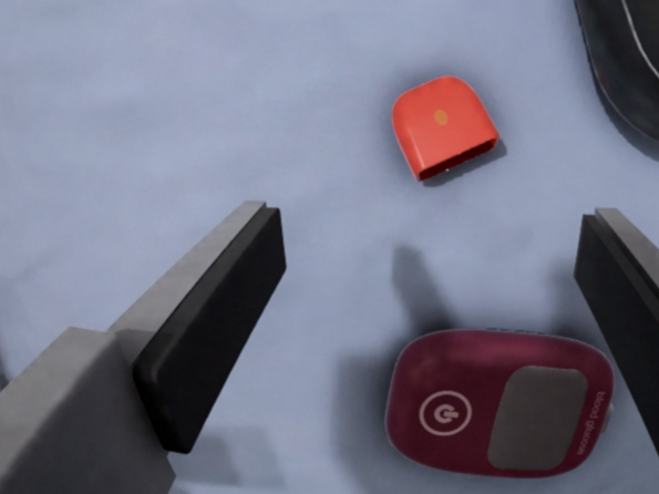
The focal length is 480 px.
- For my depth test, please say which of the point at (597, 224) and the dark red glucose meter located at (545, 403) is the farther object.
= dark red glucose meter located at (545, 403)
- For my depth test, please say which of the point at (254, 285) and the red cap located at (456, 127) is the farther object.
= red cap located at (456, 127)
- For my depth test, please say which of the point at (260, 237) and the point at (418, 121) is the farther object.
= point at (418, 121)
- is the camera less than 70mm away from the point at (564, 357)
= Nope.
